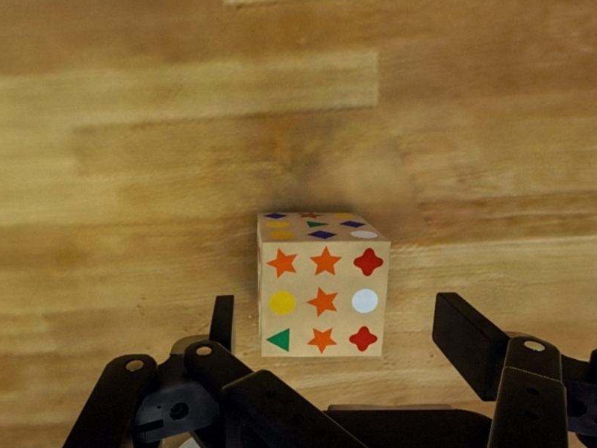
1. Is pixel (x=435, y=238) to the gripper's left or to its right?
Right
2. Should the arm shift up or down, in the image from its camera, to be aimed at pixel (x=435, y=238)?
Up
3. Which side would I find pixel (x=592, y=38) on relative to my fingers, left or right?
Right
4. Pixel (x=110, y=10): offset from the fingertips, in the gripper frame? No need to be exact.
Left: 11 centimeters, then up: 13 centimeters, then forward: 7 centimeters
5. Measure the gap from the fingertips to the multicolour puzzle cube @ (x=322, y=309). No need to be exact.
1 centimeter
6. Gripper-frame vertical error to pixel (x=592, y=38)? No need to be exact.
Up: 12 centimeters
